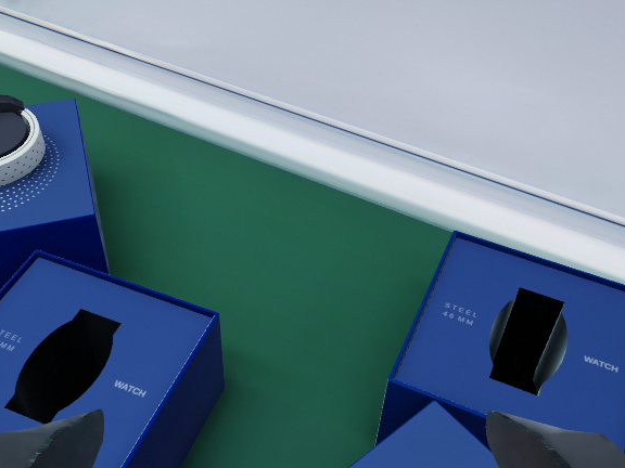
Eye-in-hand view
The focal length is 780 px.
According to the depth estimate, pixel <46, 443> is 137 millimetres from the camera.
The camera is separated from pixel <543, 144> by 657 millimetres.
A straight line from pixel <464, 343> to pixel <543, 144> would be 292 millimetres long.
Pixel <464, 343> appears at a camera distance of 423 millimetres.
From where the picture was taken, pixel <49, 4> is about 787 millimetres away.
